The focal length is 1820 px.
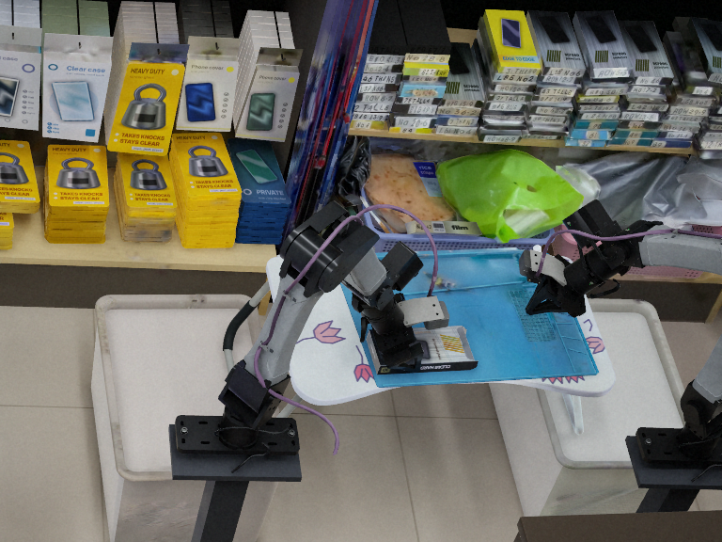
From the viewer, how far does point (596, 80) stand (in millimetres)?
3587

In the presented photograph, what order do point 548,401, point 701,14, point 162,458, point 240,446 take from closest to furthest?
point 240,446, point 162,458, point 548,401, point 701,14

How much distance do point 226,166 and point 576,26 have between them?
0.758 metres

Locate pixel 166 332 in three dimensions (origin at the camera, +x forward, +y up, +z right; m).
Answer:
(3.436, -0.116, -0.367)

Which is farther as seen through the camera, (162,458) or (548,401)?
(548,401)

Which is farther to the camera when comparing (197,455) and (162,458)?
(162,458)

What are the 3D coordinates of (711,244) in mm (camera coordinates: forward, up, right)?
(2902, 43, 559)

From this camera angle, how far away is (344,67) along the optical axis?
11.293ft

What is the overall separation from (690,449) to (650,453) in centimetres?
6.9

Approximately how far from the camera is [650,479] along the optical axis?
3.107 m

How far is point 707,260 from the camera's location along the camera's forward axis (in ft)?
9.544

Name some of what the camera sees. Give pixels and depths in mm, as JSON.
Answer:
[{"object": "green plastic bag", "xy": [525, 201], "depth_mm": 3663}]

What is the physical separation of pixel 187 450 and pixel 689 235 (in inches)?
34.65

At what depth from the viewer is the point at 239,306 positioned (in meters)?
3.511

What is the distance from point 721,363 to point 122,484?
105.6 centimetres

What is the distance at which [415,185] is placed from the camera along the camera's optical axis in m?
3.782

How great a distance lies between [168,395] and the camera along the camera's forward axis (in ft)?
10.936

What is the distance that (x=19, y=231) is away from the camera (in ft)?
11.888
